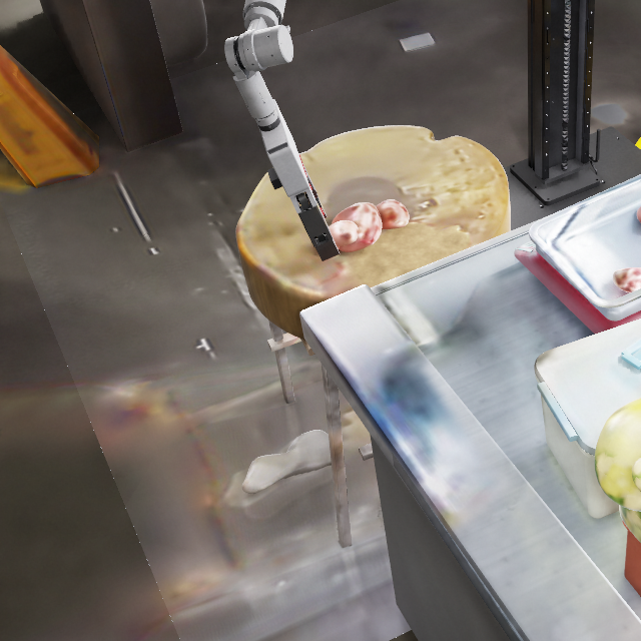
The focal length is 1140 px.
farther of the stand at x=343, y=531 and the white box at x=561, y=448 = stand
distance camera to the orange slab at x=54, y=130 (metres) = 4.0
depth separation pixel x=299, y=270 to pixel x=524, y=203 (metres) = 0.7
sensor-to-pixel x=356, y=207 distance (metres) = 2.4
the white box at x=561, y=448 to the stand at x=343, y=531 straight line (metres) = 1.1
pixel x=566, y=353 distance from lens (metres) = 1.7
